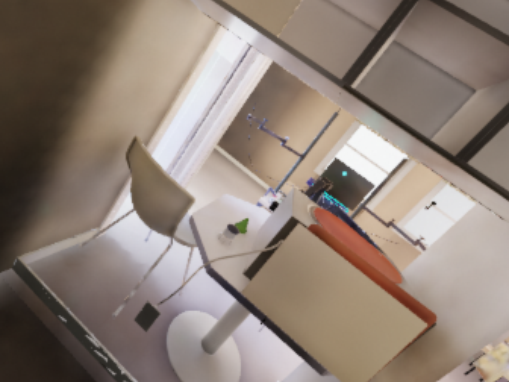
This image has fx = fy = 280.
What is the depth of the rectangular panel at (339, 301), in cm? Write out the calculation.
Real size: about 30.6 cm
Opposite edges: (302, 346), (363, 273)
Size in pixels = sqrt((363 - 302)^2 + (346 - 273)^2) = 95 px
Distance = focal length * real size / size in pixels = 280 * 30.6 / 95 = 90.2 cm
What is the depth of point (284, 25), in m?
1.067
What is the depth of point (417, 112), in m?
0.961
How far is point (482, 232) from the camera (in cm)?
102.0
